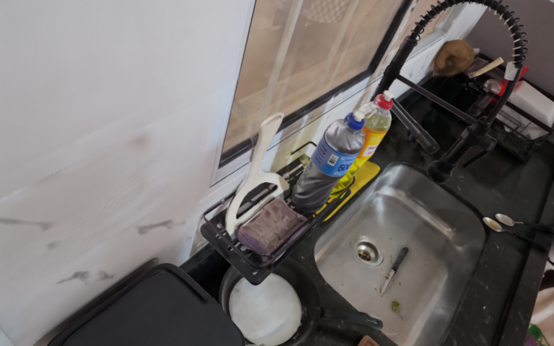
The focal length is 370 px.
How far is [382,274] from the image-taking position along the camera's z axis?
107.3 cm

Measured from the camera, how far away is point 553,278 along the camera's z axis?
1.154 metres

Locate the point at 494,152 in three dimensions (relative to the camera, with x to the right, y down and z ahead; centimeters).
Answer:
(80.7, -7.5, 136.3)

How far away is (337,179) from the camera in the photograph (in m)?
0.616

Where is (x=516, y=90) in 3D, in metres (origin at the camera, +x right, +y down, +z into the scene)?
(0.864, -0.300, 1.327)

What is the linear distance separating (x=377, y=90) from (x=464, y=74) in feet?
2.356

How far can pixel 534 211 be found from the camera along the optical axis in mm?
1196

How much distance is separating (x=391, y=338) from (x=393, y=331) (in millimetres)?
20

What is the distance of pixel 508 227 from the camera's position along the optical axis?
110.8 centimetres

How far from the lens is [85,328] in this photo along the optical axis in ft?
1.474

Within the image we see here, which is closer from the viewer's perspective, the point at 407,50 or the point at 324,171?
the point at 324,171

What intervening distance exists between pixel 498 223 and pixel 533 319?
397mm

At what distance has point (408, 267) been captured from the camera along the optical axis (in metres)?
1.112

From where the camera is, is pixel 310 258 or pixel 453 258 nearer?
pixel 310 258

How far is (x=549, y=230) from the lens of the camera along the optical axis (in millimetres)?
1107

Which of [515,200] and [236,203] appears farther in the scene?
[515,200]

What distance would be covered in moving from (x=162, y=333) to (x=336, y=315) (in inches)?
14.95
